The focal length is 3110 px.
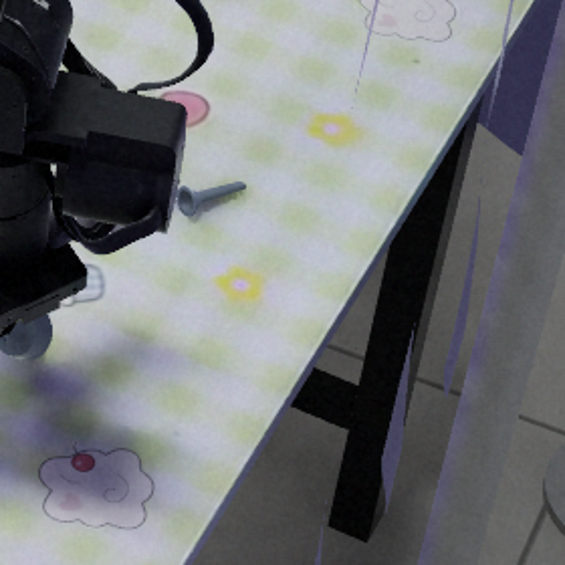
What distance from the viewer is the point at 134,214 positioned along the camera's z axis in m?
1.686

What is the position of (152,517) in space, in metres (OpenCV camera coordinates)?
(-0.077, 0.139, 1.834)

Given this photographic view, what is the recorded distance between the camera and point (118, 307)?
6.399 ft

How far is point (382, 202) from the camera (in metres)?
2.049

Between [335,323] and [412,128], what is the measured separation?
7.53 inches

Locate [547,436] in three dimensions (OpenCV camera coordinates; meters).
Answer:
(0.250, 0.145, 2.936)

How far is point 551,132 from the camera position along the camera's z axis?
1.011m

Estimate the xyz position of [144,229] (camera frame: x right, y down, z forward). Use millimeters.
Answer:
(-74, -29, 1676)

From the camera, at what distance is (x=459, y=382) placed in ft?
9.747

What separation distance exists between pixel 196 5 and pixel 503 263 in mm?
680

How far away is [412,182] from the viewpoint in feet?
6.779

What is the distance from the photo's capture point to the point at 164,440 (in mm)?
1878

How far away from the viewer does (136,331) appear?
6.358 feet

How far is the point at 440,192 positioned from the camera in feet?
8.221
